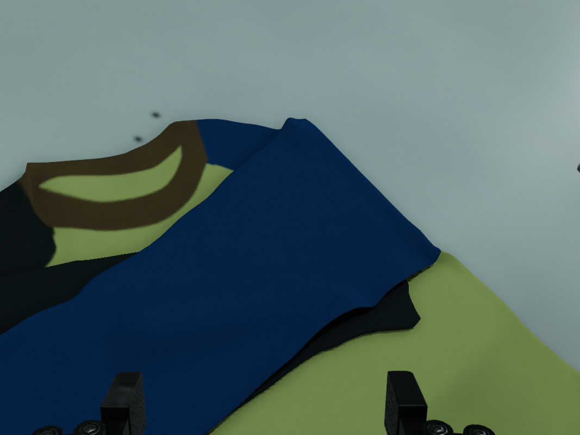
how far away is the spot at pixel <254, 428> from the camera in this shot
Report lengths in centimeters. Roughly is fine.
33 centimeters
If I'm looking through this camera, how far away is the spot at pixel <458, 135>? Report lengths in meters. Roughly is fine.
0.58 meters
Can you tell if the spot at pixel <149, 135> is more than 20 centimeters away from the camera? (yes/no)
yes
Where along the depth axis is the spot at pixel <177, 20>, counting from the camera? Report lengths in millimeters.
546 millimeters
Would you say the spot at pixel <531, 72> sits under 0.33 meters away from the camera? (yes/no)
no
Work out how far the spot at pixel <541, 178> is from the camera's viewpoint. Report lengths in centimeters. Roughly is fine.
58 centimeters
